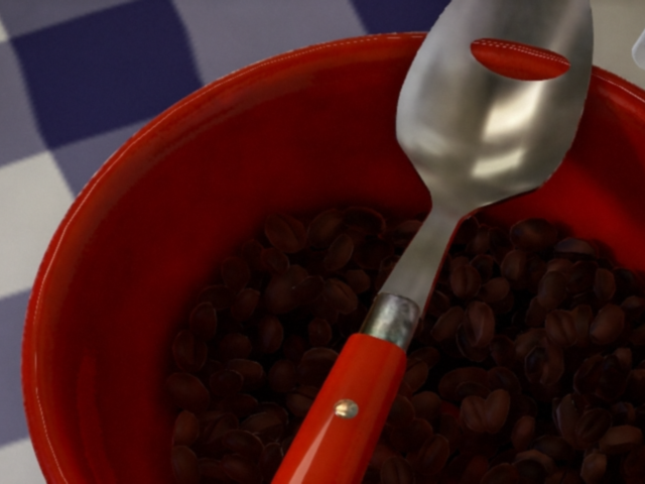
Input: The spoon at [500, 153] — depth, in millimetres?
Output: 526 millimetres.
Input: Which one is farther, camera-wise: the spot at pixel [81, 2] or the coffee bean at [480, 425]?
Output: The spot at pixel [81, 2].
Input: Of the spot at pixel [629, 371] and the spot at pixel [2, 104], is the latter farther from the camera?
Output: Yep.
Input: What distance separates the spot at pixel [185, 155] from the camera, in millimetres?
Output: 527 millimetres.
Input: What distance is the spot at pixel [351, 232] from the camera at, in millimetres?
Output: 549 millimetres.
